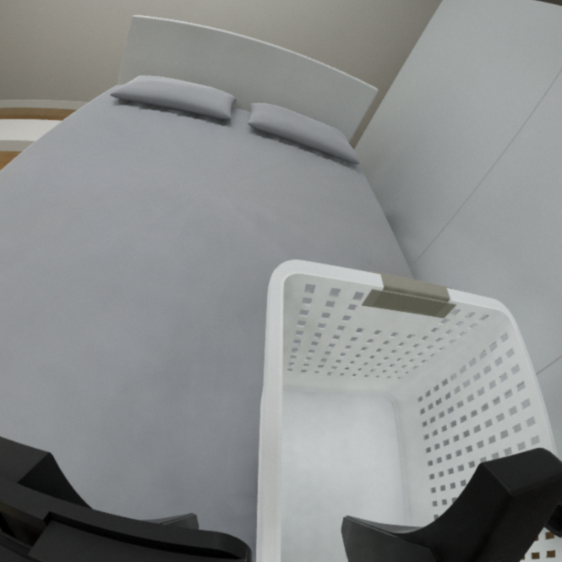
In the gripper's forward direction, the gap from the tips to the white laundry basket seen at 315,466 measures 9 inches.
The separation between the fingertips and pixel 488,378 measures 11 inches.
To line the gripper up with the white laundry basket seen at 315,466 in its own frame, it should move 2 inches right and 6 inches down.
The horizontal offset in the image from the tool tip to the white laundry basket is 2 inches right.
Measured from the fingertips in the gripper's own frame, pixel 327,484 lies 3 inches right, 7 inches down and 8 inches forward.
